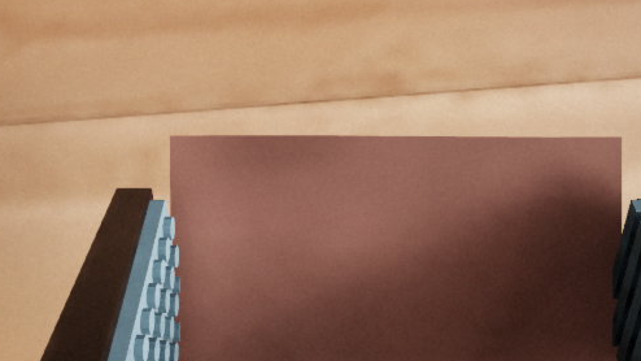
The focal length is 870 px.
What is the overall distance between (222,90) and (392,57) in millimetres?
41

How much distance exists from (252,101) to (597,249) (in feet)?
0.342

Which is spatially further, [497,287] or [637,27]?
[637,27]

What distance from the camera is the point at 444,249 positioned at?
12.4 cm

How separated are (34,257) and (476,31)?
11.7cm

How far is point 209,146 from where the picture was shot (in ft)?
0.401

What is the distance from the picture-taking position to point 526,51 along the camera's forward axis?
208mm

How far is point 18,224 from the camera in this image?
20.5cm

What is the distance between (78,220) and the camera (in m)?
0.204

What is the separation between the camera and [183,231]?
0.403ft

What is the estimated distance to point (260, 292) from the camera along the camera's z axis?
12.3 cm

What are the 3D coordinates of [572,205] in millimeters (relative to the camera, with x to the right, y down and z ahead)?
(36, 4, 124)

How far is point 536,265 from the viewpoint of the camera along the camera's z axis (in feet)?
0.408

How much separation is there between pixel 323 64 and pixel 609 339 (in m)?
0.106

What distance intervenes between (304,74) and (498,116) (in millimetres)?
47

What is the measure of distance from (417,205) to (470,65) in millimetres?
93

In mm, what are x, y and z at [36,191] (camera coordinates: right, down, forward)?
(-66, 3, 205)

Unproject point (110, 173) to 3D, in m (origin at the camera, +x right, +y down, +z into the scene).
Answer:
(-0.049, -0.002, 0.206)

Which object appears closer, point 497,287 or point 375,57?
point 497,287

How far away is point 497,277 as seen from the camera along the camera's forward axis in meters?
0.124

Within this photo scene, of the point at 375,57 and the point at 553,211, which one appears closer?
the point at 553,211
